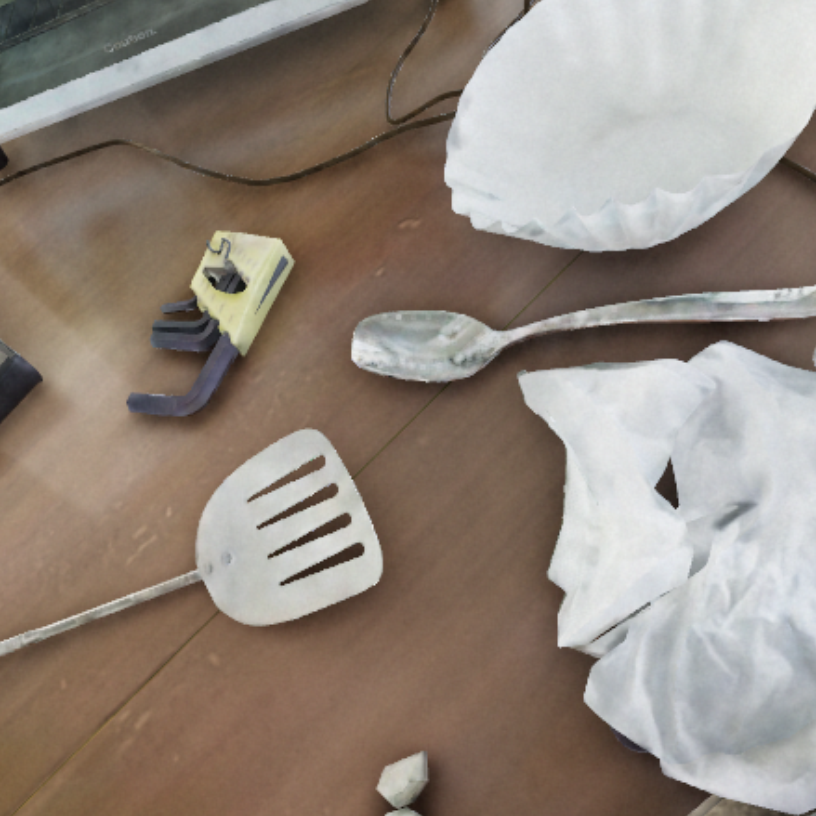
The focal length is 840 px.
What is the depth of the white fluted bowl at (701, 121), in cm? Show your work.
Actual size ≈ 14.9 cm
Edges: (455, 113), (811, 113)
Size in pixels = 811 - 455 = 356 px
Distance from the camera = focal length * actual size / size in pixels = 840 * 14.9 / 356 = 35.2 cm
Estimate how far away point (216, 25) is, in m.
0.496
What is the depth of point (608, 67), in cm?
38.4
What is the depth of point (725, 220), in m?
0.358
